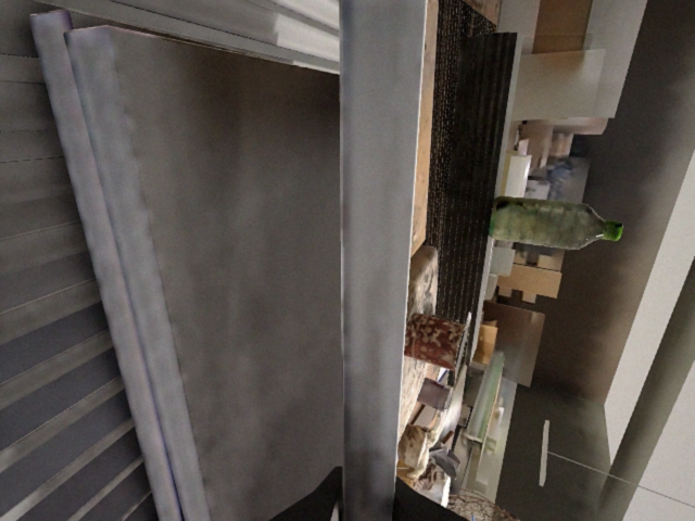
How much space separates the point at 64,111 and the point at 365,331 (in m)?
0.088

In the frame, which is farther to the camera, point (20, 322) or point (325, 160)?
point (325, 160)

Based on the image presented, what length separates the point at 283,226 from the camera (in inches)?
5.47

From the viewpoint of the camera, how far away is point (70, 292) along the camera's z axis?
103 mm

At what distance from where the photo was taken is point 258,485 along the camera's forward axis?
0.150 metres

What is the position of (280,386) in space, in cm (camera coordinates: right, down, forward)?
(-2.8, 5.3, 15.5)

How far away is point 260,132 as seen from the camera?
0.388 ft

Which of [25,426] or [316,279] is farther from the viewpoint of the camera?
[316,279]

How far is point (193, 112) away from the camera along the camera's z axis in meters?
0.093

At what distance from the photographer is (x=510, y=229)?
0.642 m

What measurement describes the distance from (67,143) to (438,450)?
1.277m

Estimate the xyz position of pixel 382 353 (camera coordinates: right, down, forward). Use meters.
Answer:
(0.008, 0.021, 0.084)

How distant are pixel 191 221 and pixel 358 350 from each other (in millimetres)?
55

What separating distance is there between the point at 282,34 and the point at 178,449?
179 mm

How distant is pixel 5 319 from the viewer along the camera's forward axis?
9.1cm

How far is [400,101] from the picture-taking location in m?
0.064

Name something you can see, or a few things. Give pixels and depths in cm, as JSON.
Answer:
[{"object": "green capped clear bottle", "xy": [570, 225], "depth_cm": 60.1}, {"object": "board", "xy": [370, 312], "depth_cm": 8.0}, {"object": "black strip", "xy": [474, 328], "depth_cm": 79.4}, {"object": "black strips", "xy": [484, 78], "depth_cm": 58.8}]
